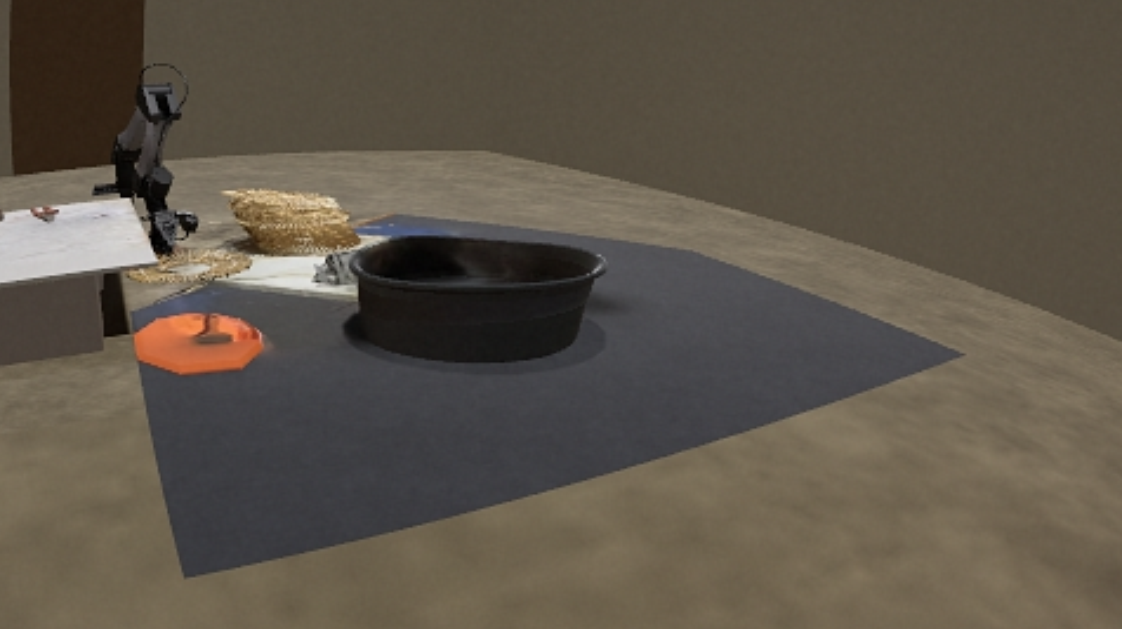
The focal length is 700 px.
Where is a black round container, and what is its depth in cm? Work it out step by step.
Position in the image: (515, 312)
Endpoints: (358, 299), (586, 299)
Size in the image = 586 - 358 = 228 px
Physical size ~ 40.6 cm
Distance from the camera = focal length * physical size / size in the image = 700 * 40.6 / 228 = 124.6 cm
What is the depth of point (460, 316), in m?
1.137
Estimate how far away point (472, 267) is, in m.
1.509
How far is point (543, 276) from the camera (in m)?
1.470
